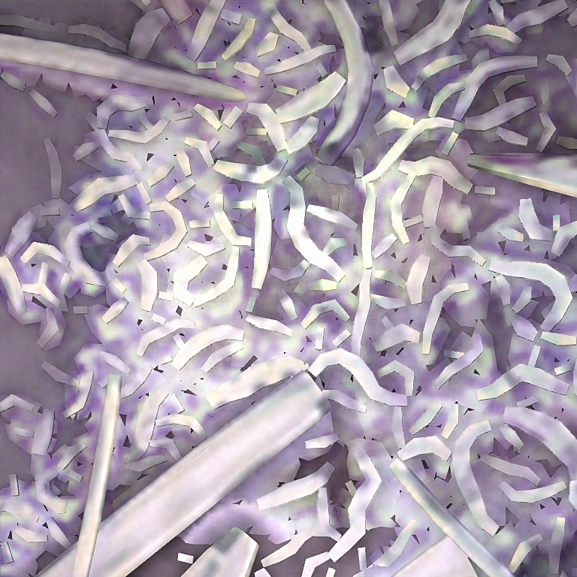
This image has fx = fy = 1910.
The camera sees the long wood shaving near x=333, y=147 at a depth of 62cm.
The camera sees the point at x=15, y=26 at a depth of 62cm.
The Euclidean distance from the point at x=15, y=26 to the long wood shaving near x=333, y=147 measures 11cm.
The point at x=89, y=65 has a depth from the camera of 62cm.
